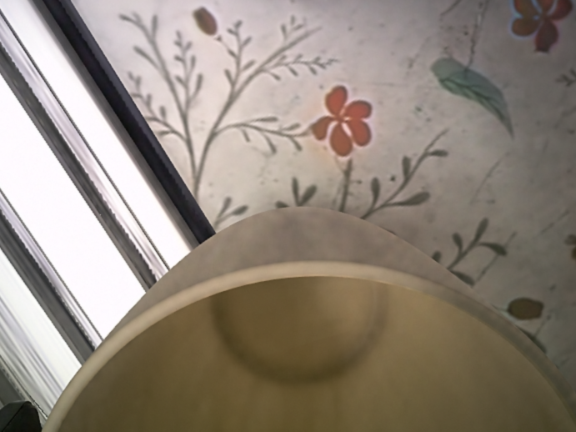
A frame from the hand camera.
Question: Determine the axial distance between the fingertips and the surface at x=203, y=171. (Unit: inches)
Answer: 3.4 inches

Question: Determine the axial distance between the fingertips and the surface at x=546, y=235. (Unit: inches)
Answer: 3.1 inches

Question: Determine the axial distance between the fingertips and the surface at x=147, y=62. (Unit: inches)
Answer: 3.9 inches

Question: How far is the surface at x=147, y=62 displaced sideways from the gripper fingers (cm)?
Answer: 4.2 centimetres to the left

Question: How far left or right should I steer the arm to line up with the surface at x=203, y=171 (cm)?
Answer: 2.6 centimetres to the left

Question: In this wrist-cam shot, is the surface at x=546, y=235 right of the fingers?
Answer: Yep

